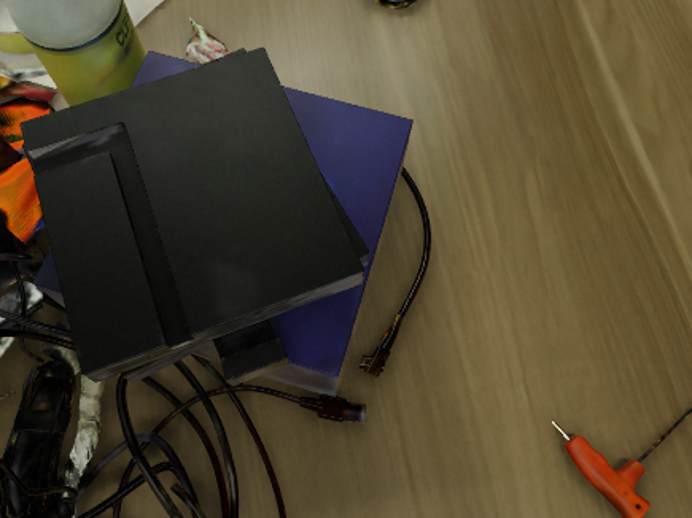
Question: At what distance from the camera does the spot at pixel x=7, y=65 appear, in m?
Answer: 0.490 m

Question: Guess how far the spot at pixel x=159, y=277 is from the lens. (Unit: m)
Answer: 0.317 m

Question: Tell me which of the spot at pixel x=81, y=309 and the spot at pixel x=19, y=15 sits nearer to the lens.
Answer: the spot at pixel x=81, y=309

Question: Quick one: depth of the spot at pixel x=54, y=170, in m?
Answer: 0.327 m

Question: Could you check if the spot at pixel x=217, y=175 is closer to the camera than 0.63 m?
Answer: yes

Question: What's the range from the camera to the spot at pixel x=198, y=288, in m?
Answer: 0.308 m

